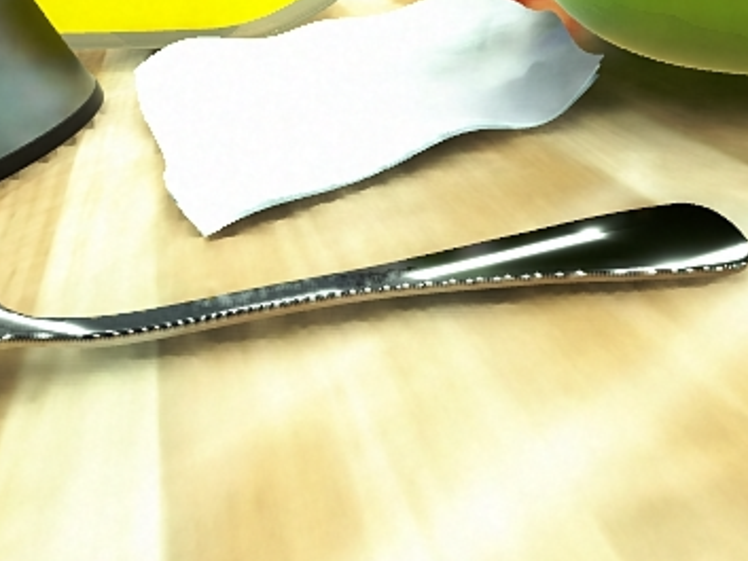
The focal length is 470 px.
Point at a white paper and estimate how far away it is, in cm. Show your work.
Location: (244, 109)
Edges: (161, 148), (559, 17)
Size in the image = sqrt((559 - 161)^2 + (148 - 17)^2) = 419 px
Actual size: about 14.1 cm
Distance = focal length * actual size / size in the image = 470 * 14.1 / 419 = 15.8 cm
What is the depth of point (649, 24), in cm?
11.3
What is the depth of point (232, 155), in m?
0.141
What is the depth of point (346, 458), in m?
0.069
